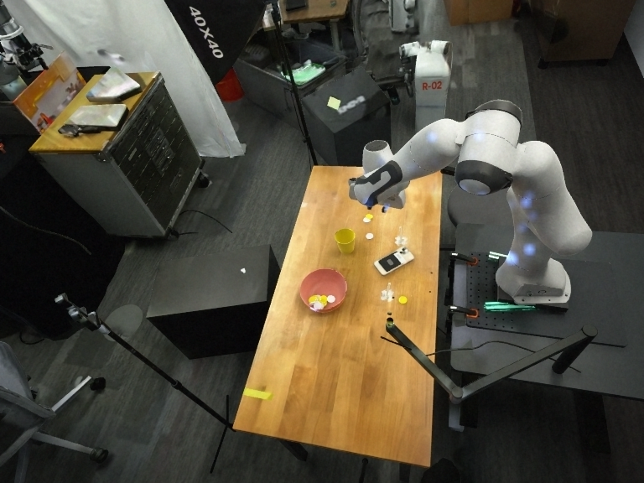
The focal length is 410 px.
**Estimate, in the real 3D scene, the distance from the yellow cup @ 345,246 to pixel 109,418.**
about 1.61m

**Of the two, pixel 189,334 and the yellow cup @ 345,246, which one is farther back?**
pixel 189,334

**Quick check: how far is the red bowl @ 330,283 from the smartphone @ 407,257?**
about 0.30m

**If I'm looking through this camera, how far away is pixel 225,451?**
about 1.95m

